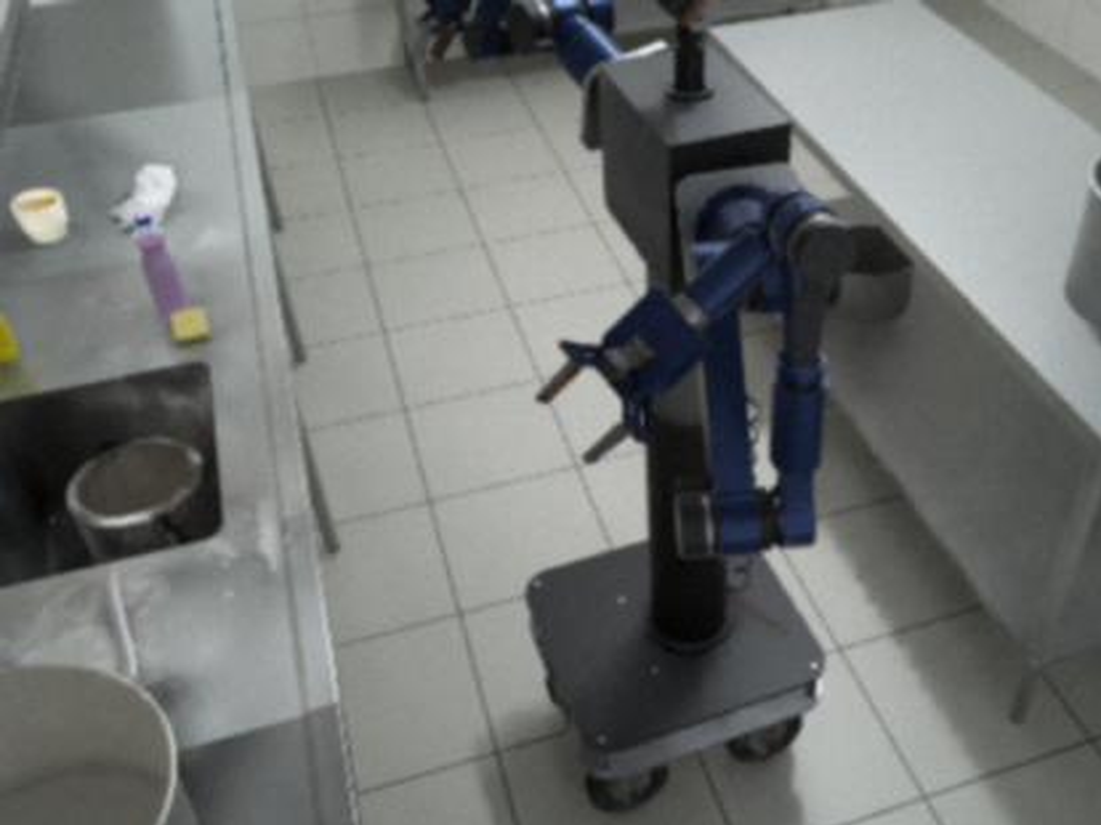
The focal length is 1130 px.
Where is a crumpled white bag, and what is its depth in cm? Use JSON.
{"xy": [155, 200], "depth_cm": 258.7}
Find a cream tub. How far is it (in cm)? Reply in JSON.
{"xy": [43, 206], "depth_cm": 254.0}
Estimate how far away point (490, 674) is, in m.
2.724
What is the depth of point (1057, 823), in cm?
242.4
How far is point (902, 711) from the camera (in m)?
2.639
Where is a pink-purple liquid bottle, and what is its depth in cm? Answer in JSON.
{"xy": [158, 262], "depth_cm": 220.9}
